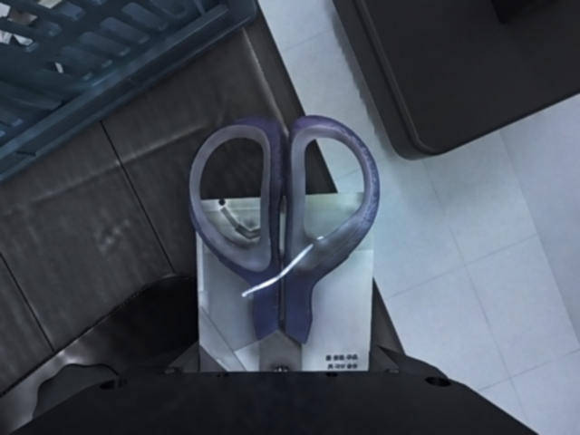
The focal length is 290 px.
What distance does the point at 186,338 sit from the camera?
0.502 feet

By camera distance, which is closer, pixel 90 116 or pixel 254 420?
pixel 254 420

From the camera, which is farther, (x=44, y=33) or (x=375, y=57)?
(x=375, y=57)

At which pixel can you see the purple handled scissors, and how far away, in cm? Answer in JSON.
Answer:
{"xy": [266, 280], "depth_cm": 11.2}

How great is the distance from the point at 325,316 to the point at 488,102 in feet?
2.526

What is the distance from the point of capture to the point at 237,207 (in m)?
0.118

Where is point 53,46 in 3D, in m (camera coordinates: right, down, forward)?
(-0.083, -0.060, 0.101)

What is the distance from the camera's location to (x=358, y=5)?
25.87 inches

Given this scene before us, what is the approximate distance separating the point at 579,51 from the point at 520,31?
144 millimetres

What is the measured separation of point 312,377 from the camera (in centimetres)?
6.5

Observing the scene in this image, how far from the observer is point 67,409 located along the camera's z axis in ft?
0.167

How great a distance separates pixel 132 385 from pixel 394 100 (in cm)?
74.4

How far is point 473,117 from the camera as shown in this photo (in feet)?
2.207

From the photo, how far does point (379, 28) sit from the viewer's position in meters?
0.655

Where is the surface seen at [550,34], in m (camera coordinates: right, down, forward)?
(0.592, -0.415, 0.657)

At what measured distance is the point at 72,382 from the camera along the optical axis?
15.4 cm

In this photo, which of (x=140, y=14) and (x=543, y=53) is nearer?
(x=140, y=14)

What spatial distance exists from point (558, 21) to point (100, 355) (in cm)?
101.1
